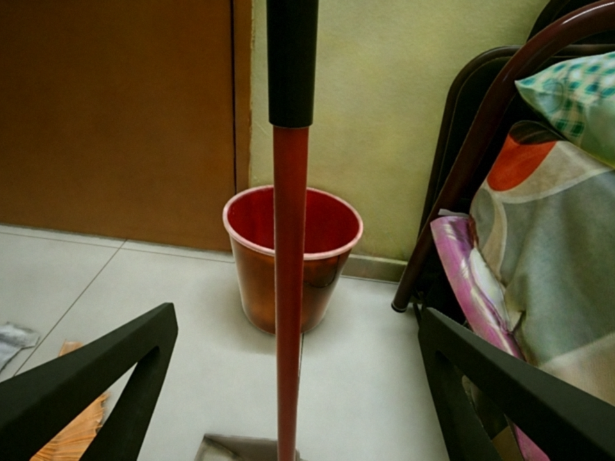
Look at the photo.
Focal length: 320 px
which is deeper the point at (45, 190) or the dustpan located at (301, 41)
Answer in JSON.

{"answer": "point at (45, 190)"}

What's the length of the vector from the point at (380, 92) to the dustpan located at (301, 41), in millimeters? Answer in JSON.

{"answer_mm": 633}

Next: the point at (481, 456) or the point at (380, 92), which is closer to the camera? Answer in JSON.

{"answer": "point at (481, 456)"}

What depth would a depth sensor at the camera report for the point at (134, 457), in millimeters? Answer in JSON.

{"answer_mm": 90}

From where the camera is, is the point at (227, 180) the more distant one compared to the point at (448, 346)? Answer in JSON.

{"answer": true}

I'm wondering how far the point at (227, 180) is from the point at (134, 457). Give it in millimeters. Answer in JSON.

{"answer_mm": 825}

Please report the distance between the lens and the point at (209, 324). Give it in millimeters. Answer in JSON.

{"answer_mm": 831}

